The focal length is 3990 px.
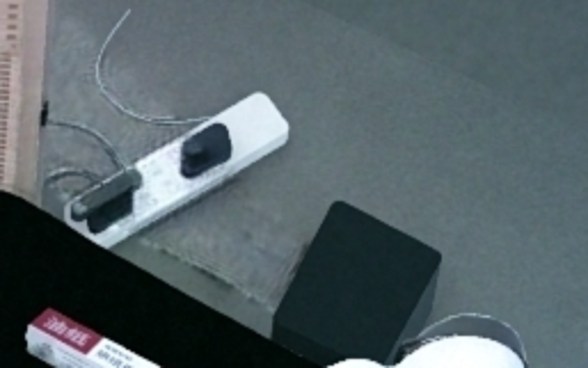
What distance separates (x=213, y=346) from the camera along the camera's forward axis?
14.825 ft

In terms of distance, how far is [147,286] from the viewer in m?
4.57

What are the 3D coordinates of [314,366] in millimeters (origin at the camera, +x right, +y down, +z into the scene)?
(23, 207, 4514)

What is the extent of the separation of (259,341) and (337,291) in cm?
84.1

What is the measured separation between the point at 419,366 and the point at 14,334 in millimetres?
961

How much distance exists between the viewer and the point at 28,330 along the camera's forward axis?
4.46m

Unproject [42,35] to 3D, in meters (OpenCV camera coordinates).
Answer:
(-0.280, -0.166, 4.454)

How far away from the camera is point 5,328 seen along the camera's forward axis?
14.793 ft

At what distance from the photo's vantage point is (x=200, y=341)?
4.52 metres

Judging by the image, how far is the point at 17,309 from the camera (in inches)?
178.23

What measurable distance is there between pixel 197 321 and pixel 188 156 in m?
1.06

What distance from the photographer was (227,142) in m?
5.61

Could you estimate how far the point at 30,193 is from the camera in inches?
183.68
